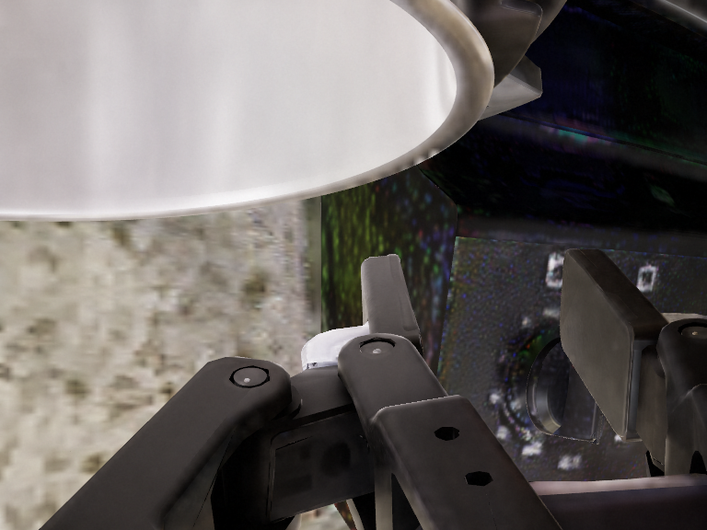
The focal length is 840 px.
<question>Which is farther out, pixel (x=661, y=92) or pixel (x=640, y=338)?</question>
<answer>pixel (x=661, y=92)</answer>
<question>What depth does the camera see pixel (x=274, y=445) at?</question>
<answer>approximately 0.118 m</answer>
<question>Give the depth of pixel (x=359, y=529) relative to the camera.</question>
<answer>approximately 0.124 m</answer>
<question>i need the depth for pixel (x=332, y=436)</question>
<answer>approximately 0.121 m</answer>
